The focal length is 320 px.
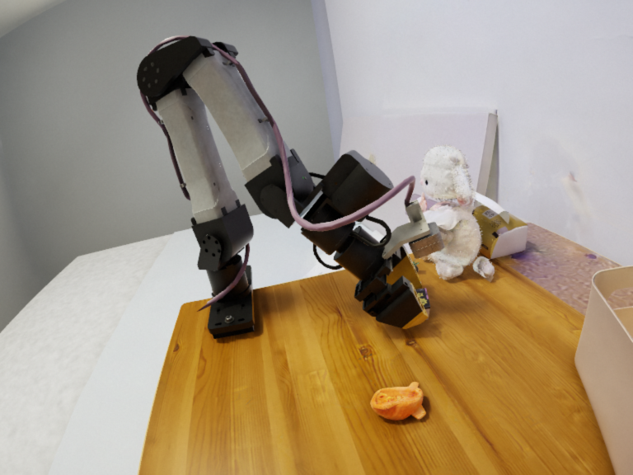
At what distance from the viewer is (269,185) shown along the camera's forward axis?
0.374m

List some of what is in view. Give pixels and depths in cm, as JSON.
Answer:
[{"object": "fluffy plush toy", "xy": [461, 236], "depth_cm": 46.0}]

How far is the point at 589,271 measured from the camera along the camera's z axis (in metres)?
0.419

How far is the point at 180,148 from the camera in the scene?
41.2cm

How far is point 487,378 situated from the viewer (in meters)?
0.293

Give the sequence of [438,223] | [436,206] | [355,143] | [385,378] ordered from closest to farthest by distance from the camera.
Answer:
[385,378]
[438,223]
[436,206]
[355,143]

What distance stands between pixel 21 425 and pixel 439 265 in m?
1.096

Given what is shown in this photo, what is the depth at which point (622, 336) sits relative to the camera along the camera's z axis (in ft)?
0.543

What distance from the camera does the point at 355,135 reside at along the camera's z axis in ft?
5.241

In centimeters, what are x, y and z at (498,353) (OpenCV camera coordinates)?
(22.2, 14.2, 32.3)

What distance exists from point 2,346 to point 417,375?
5.011ft

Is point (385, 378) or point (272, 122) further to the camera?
point (272, 122)

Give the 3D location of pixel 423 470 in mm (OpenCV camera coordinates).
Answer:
(94, 204, 213)

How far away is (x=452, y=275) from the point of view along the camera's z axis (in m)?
0.485

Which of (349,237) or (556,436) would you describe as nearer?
(556,436)

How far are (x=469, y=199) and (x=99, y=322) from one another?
47.83 inches

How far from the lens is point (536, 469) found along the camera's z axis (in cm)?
17.5

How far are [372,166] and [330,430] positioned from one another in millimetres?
302
